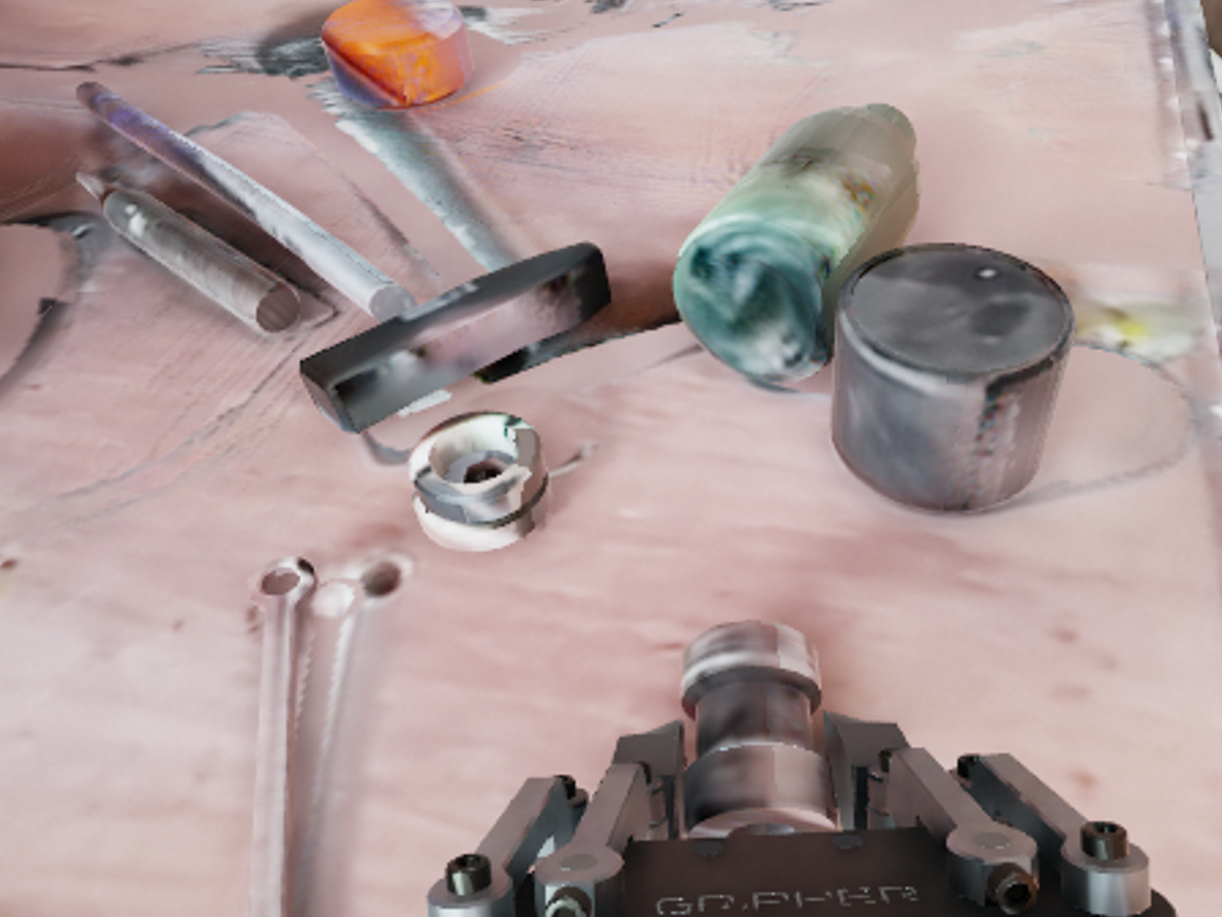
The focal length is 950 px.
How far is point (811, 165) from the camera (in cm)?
31.1
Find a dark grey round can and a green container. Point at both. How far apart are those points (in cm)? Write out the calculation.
Dark grey round can: pixel (934, 473), depth ≈ 27.0 cm
Green container: pixel (866, 173), depth ≈ 31.7 cm
Gap across the image ≈ 10.2 cm
Depth gap = 31.7 - 27.0 = 4.7 cm
Straight-line distance = √(gap across the image² + depth gap²) = √(10.2² + 4.7²) = 11.2 cm
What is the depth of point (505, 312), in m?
0.320
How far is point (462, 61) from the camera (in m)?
0.473
